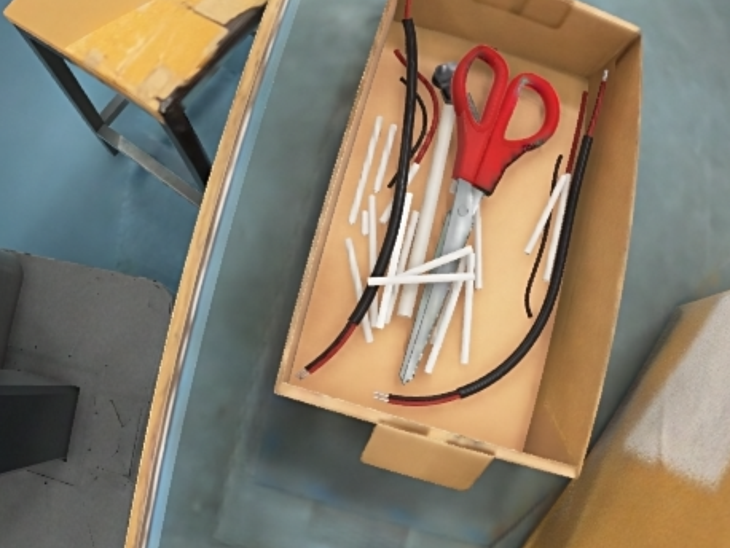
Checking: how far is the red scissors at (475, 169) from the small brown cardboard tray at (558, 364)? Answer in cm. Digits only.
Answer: 10.2
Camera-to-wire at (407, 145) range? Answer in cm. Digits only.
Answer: 28.3
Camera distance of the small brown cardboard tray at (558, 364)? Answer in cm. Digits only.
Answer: 26.0
